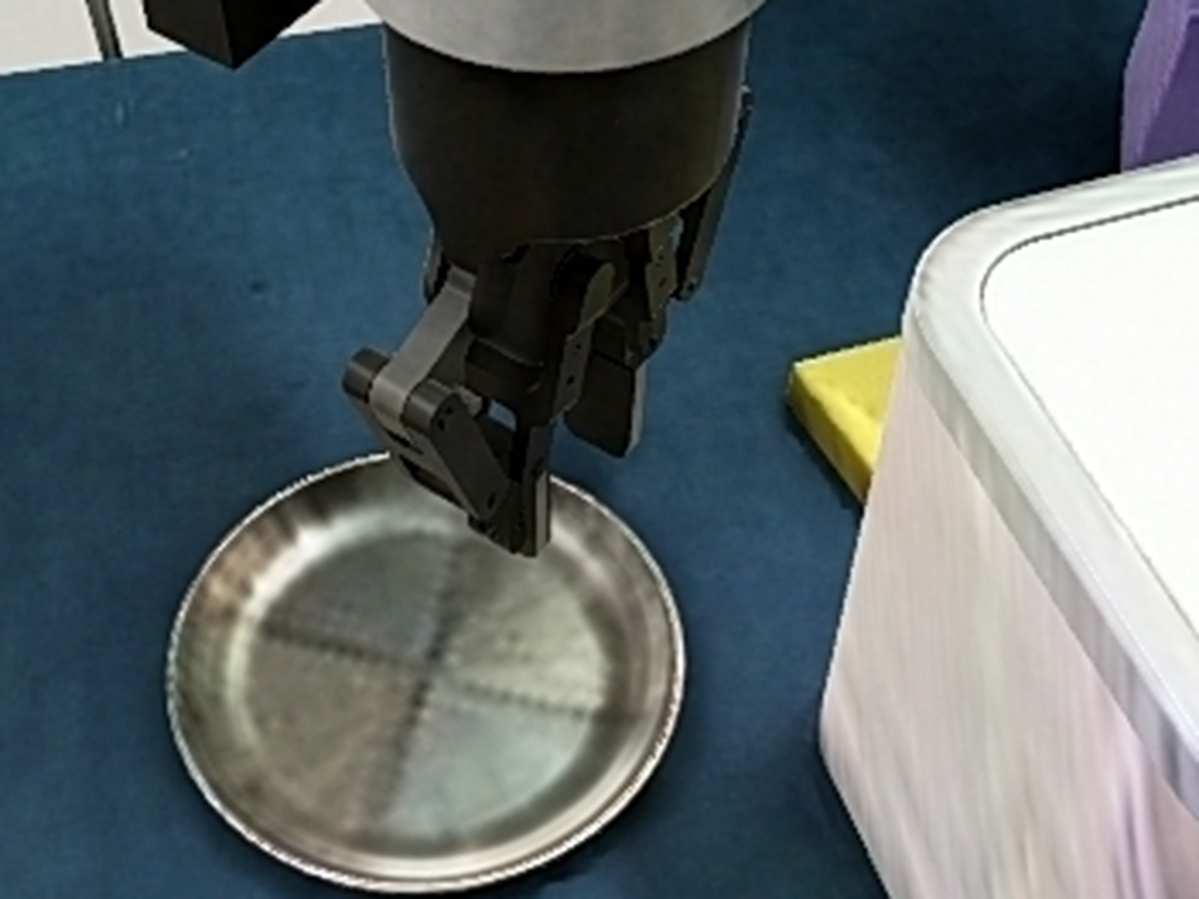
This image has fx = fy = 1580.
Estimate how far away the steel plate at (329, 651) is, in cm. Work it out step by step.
Real span ≈ 14.0 cm
Opposite edges: (168, 648), (679, 709)
Span in the image = √((679 − 168)² + (709 − 648)²) = 515 px
Distance = focal length × real span / span in the image = 1580 × 14.0 / 515 = 43.0 cm
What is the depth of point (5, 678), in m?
0.448
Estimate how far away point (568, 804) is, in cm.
40.9
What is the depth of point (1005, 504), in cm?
26.3
